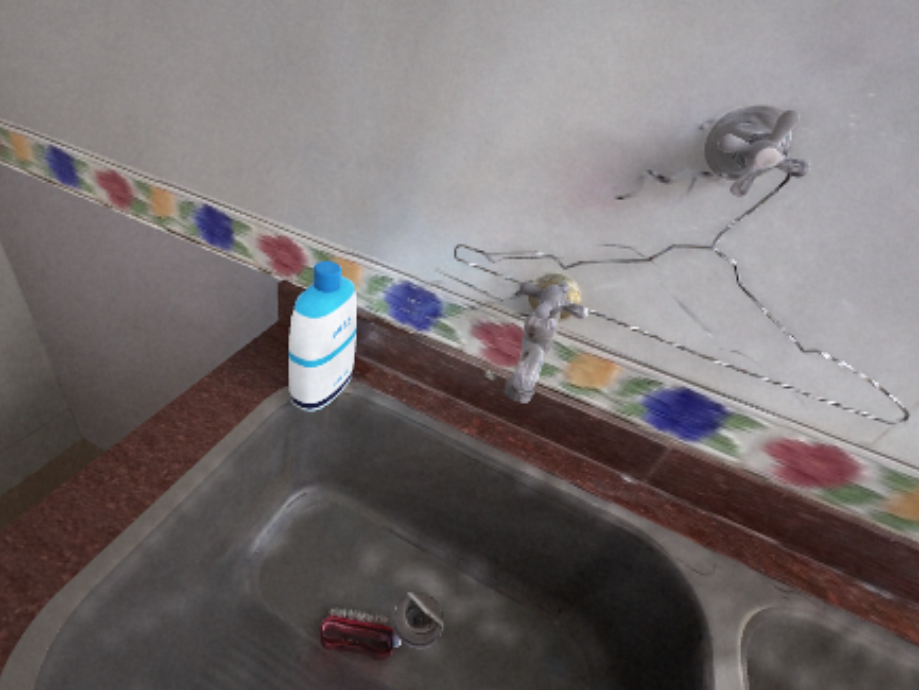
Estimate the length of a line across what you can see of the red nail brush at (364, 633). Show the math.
Actual size ≈ 10.3 cm
Opposite edges: (320, 627), (398, 639)
Apparent size = √((398 − 320)² + (639 − 627)²) = 79 px
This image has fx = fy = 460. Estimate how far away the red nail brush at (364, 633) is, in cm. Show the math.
Depth = focal length × actual size / apparent size = 460 × 10.3 / 79 = 60.0 cm
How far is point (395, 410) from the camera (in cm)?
62.3
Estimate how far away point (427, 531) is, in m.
0.709
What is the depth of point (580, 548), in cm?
58.4
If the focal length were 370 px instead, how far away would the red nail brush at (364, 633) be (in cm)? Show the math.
Depth = focal length × actual size / apparent size = 370 × 10.3 / 79 = 48.2 cm
